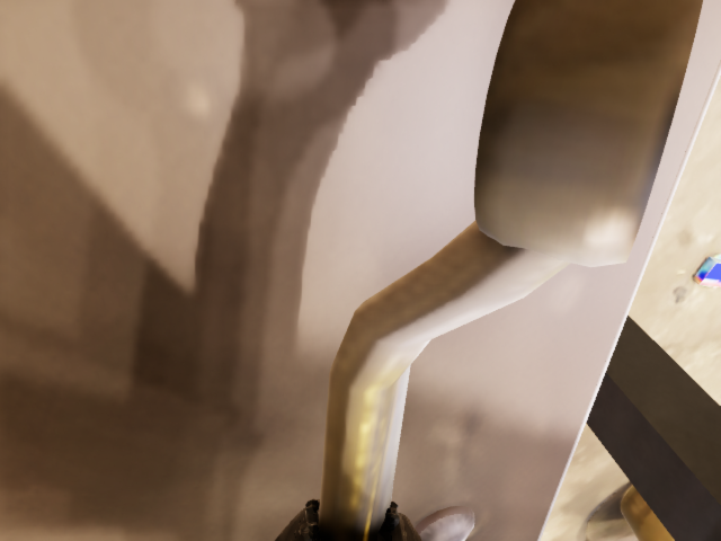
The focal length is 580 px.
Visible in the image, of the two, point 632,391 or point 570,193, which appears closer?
point 570,193

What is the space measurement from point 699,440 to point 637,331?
0.247 ft

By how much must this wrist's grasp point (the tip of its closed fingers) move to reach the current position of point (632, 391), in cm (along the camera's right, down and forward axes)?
(14.1, 2.0, 20.5)

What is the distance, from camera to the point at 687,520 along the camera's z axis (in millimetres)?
266

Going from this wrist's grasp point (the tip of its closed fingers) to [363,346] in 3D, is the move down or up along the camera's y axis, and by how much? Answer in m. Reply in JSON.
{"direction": "up", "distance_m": 0.035}

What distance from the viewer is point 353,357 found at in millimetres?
63

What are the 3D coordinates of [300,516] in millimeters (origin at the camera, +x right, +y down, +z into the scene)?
(-9, 35, 83)

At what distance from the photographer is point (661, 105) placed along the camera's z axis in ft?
0.119

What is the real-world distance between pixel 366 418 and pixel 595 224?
3.5 centimetres

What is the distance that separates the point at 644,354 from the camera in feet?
1.045

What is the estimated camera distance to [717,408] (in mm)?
289

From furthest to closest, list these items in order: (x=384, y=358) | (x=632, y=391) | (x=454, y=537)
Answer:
1. (x=632, y=391)
2. (x=454, y=537)
3. (x=384, y=358)

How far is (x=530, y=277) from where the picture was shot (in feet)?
0.164

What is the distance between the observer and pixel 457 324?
2.23 inches

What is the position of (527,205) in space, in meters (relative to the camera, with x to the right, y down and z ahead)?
(0.012, -0.005, 0.042)

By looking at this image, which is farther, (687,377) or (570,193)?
(687,377)

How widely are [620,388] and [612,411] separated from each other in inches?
0.67

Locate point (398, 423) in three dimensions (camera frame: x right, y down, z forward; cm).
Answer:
(0.5, 1.9, 7.3)

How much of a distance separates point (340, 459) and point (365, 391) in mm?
11

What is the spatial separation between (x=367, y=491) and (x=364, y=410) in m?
0.013

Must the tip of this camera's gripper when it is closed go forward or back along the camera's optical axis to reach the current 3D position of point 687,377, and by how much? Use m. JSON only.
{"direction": "forward", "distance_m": 0.214}

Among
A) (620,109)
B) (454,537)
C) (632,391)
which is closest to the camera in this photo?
(620,109)

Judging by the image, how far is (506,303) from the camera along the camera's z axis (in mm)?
54

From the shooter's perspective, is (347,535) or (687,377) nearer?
(347,535)

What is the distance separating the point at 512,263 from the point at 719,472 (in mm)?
273

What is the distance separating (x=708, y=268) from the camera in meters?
0.943

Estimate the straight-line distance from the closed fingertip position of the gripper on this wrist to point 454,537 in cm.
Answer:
5.1
